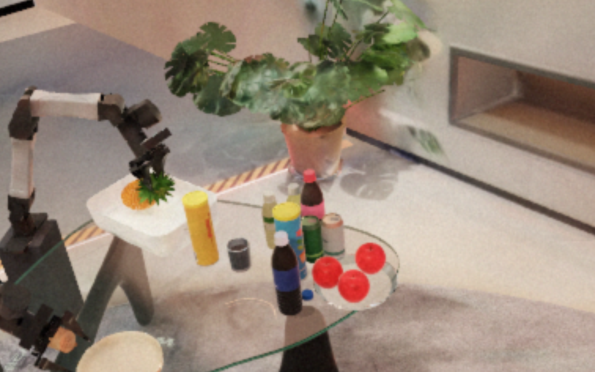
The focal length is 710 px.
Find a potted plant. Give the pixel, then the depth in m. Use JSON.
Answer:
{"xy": [303, 90], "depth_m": 2.396}

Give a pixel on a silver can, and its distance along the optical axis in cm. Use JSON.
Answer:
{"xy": [334, 240], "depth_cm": 180.1}

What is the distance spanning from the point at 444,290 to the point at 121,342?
109.0cm

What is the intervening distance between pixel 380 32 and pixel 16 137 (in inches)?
51.47

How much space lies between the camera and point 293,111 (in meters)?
2.545

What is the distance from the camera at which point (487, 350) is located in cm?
205.0

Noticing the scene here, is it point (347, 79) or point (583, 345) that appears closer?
point (583, 345)

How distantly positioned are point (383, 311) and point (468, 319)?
0.839ft

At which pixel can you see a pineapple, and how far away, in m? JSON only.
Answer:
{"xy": [144, 199], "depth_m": 2.054}

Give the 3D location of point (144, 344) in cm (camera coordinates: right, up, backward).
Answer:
(-35.9, -37.0, -163.8)

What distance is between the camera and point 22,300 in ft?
4.529

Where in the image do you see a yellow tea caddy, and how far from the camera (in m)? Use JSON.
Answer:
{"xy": [202, 234], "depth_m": 1.824}

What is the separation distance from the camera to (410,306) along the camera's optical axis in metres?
2.238

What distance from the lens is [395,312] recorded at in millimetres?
2219

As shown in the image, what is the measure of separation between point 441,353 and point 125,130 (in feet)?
3.604

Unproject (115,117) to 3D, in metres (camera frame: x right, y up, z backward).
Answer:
(-0.490, 0.185, -1.892)

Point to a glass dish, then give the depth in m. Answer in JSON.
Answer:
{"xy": [381, 284], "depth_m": 1.740}

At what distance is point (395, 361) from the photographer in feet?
6.706

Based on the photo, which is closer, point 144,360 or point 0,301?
point 0,301

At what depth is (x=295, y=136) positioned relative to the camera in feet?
9.275

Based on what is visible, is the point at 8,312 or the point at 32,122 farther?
the point at 32,122

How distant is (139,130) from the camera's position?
1.941m
